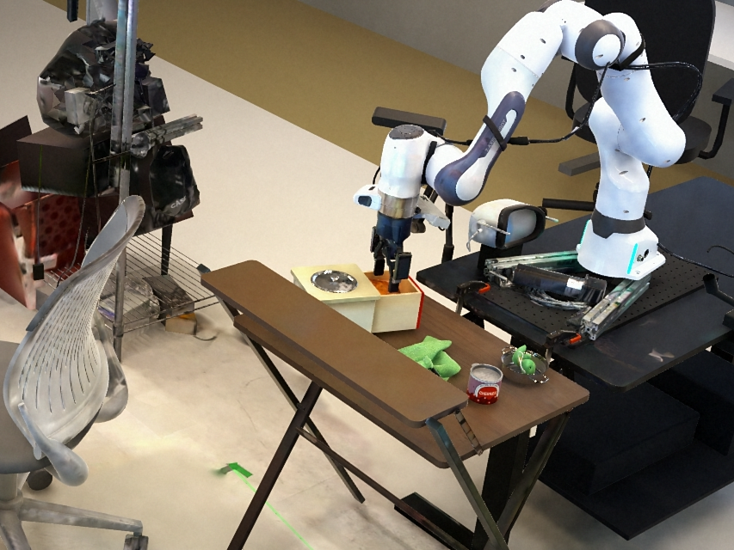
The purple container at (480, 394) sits 8.6 ft from the camera.
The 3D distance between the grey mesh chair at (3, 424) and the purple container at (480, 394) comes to 3.2 ft.
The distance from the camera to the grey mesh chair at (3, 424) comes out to 9.1 ft.
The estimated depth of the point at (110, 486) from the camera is 11.2 ft.
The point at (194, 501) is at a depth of 11.1 ft.
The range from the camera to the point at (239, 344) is 13.6 ft.
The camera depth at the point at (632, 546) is 11.3 ft.
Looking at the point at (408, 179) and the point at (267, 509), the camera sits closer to the point at (408, 179).
